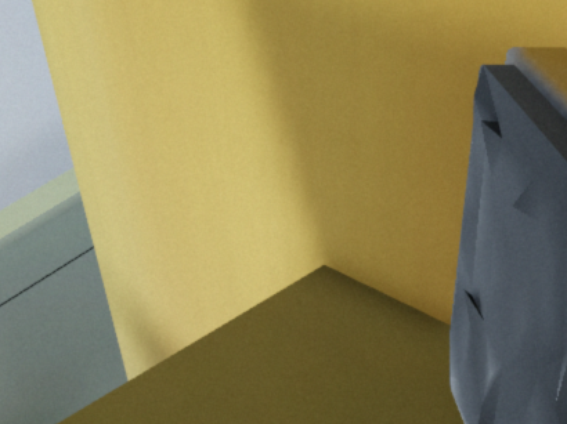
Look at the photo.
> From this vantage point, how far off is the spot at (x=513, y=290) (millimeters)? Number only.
66
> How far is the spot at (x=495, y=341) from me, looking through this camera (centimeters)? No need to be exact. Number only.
7
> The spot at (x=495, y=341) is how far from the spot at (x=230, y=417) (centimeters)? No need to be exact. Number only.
14
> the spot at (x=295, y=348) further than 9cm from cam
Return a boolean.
True
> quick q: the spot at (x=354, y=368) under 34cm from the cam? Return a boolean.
True
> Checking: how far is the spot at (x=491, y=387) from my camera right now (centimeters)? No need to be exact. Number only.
7
